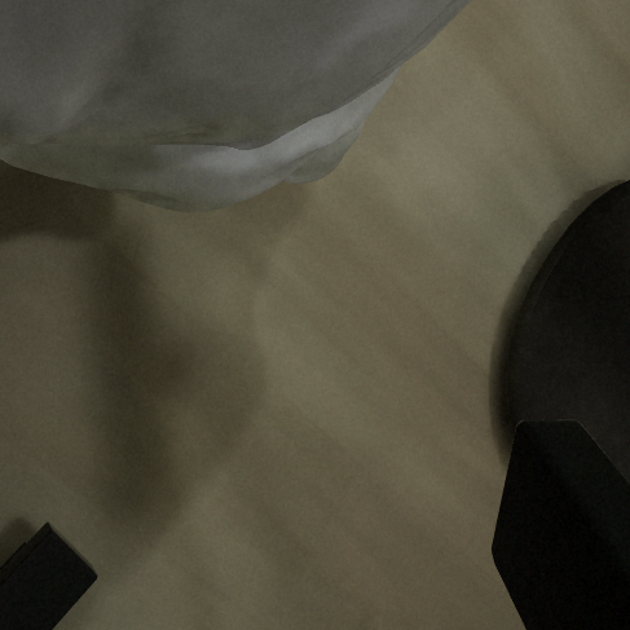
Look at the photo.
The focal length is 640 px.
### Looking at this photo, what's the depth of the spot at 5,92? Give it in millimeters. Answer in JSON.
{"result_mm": 71}

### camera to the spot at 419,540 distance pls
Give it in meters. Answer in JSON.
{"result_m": 0.957}

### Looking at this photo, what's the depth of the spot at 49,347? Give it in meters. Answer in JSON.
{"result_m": 0.668}

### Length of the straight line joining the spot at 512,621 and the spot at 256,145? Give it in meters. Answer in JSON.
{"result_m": 1.010}

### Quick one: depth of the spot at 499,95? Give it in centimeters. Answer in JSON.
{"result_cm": 104.9}

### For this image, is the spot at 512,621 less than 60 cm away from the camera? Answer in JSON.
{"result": false}

